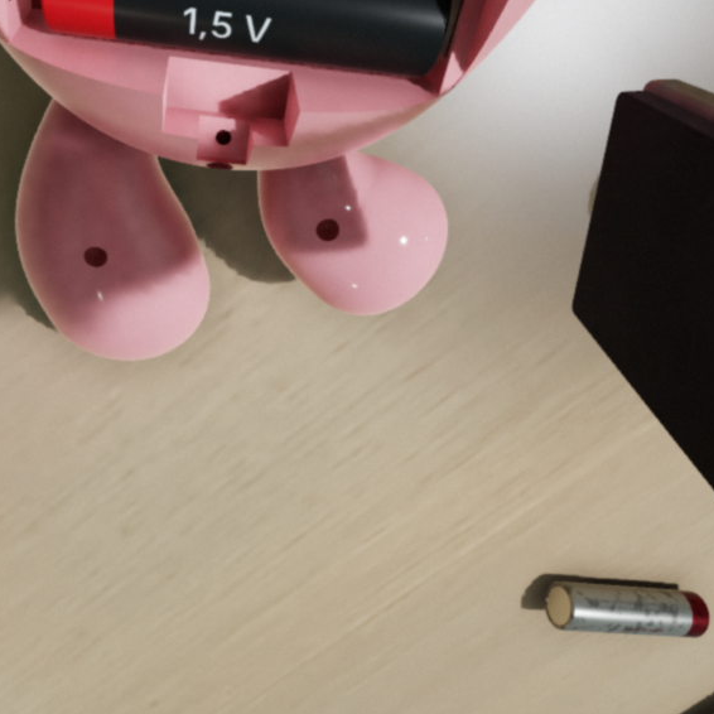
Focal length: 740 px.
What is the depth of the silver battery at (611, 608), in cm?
23.2
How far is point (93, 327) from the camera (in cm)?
14.3
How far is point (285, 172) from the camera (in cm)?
12.6
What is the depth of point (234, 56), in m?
0.097
